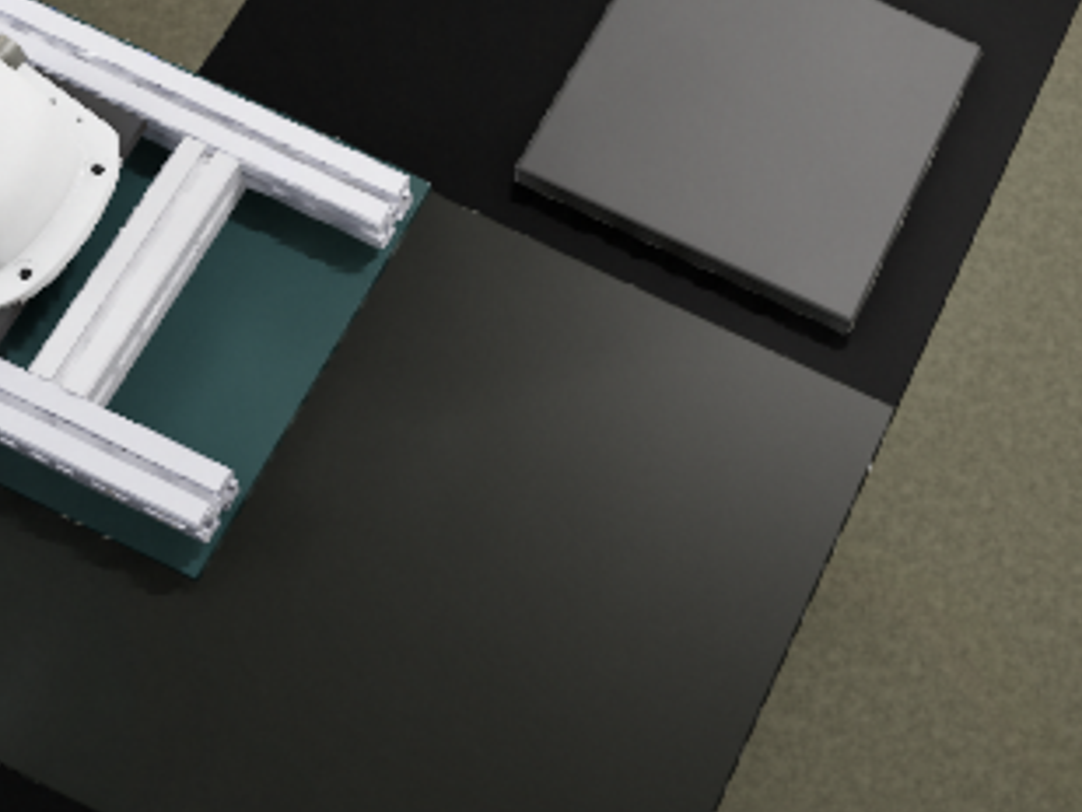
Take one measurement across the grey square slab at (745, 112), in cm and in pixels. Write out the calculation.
Actual size ≈ 25.0 cm
Opposite edges: (588, 39), (916, 192)
Size in the image = √((916 - 588)² + (192 - 39)²) = 362 px
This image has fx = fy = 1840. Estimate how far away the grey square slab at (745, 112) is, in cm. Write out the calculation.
Distance from the camera = focal length · actual size / size in the image = 1840 · 25.0 / 362 = 127.1 cm
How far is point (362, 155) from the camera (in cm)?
119.0
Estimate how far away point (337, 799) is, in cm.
108.5
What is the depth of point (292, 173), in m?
1.179
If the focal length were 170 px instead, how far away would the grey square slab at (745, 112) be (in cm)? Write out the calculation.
Distance from the camera = focal length · actual size / size in the image = 170 · 25.0 / 362 = 11.7 cm
